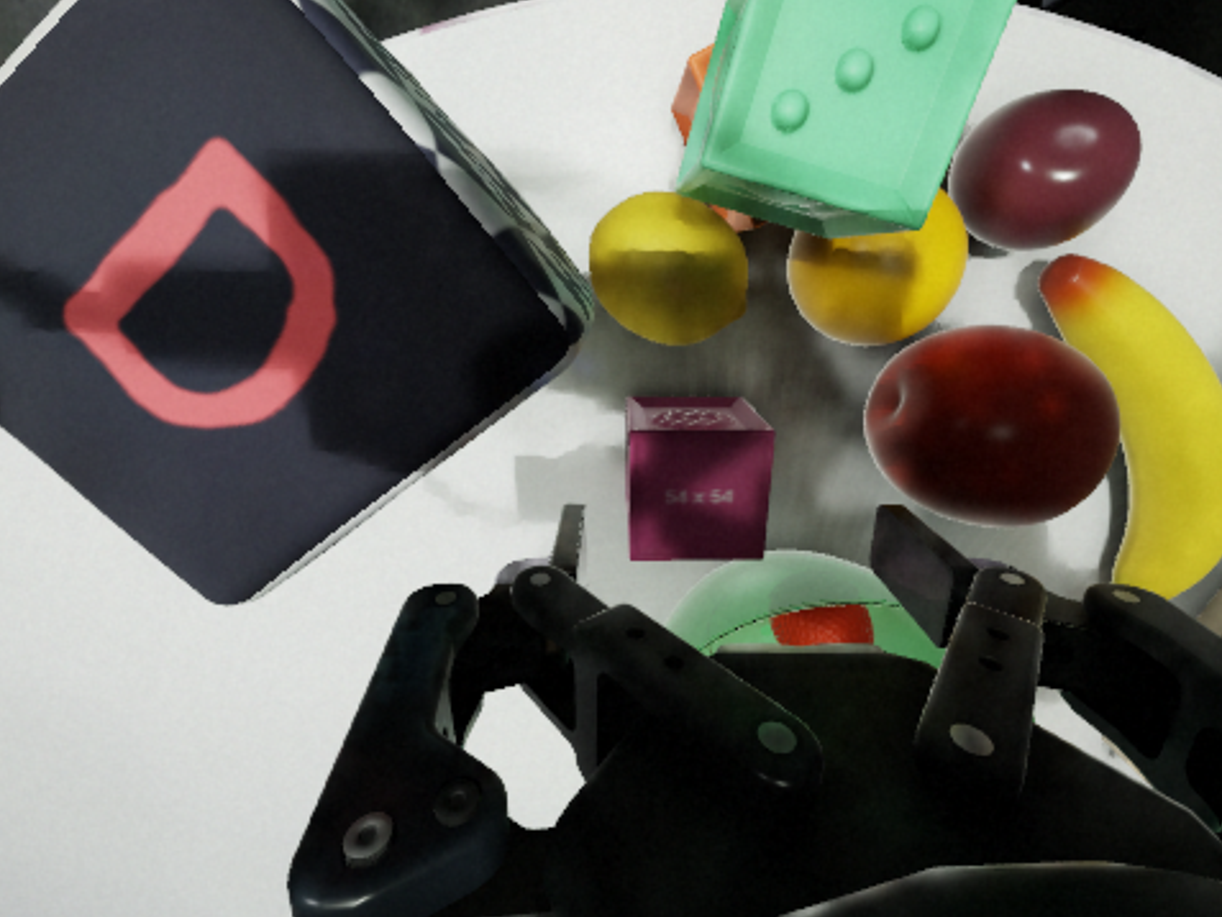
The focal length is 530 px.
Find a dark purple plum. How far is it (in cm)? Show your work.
Position in the image: (1020, 157)
Endpoints: (1013, 99), (1081, 235)
Size in pixels = √((1081 - 1013)² + (235 - 99)²) = 152 px
Real size ≈ 5.3 cm
Distance = focal length × real size / size in pixels = 530 × 5.3 / 152 = 18.5 cm
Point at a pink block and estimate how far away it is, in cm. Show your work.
Position in the image: (726, 470)
Endpoints: (625, 478), (771, 478)
Size in pixels = 771 - 625 = 146 px
Real size ≈ 5.4 cm
Distance = focal length × real size / size in pixels = 530 × 5.4 / 146 = 19.6 cm
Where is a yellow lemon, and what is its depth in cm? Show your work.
Position in the image: (682, 277)
Endpoints: (589, 267), (747, 267)
Size in pixels = 747 - 589 = 158 px
Real size ≈ 5.5 cm
Distance = focal length × real size / size in pixels = 530 × 5.5 / 158 = 18.4 cm
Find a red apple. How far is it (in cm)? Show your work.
Position in the image: (982, 395)
Endpoints: (991, 325), (991, 527)
Size in pixels = 527 - 325 = 202 px
Real size ≈ 7.2 cm
Distance = focal length × real size / size in pixels = 530 × 7.2 / 202 = 18.9 cm
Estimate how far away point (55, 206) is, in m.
0.071
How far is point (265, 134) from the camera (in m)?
0.069
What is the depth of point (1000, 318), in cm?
23.2
